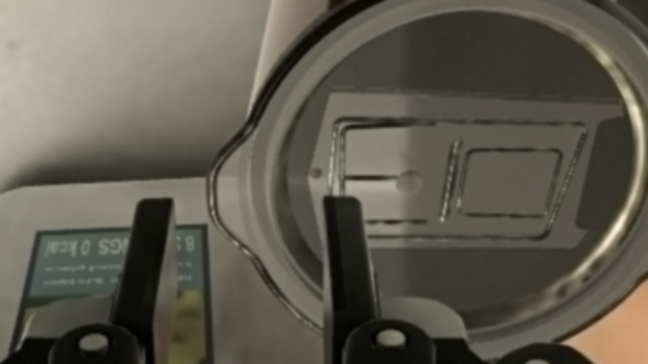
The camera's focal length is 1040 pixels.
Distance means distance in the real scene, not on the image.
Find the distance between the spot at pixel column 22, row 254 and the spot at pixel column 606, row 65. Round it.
19 cm
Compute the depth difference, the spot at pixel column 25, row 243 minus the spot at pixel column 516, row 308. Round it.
9 cm
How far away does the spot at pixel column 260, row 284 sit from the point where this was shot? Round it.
30 cm
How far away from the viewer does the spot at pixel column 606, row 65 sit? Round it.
20 cm
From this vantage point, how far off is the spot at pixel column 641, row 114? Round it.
20 cm
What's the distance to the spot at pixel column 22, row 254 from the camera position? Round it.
31 cm
